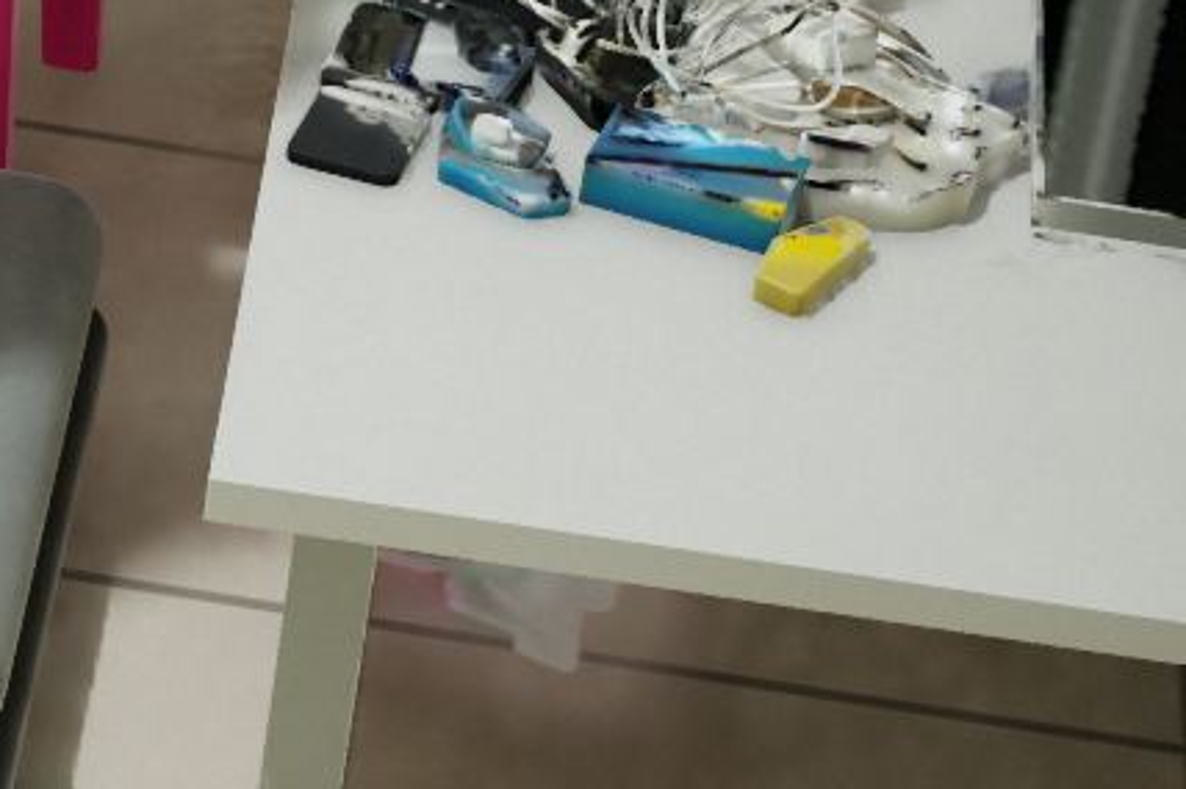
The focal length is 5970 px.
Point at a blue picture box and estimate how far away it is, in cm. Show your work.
Pixel: (635, 142)
Edge pixels: (590, 149), (797, 208)
Apparent size = √((797 − 590)² + (208 − 149)²) = 215 px
Physical size ≈ 11.1 cm
Distance from the camera = focal length × physical size ÷ apparent size = 5970 × 11.1 ÷ 215 = 308.2 cm
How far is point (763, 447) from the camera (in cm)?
291.9
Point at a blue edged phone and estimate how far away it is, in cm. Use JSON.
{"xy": [422, 59], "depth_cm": 316.6}
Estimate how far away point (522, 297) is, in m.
3.011
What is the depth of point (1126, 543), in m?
2.884
